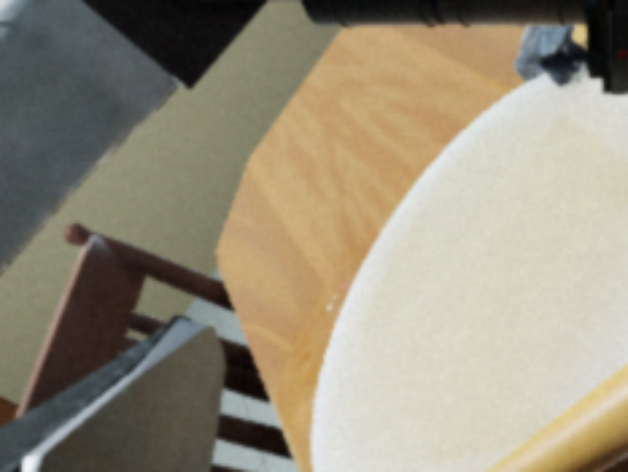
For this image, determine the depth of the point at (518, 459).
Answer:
60 centimeters
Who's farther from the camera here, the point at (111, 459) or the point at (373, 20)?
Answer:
The point at (373, 20)
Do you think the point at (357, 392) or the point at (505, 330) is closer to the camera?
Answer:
The point at (505, 330)
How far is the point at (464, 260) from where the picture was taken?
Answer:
84 centimeters
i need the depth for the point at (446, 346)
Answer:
80 centimeters
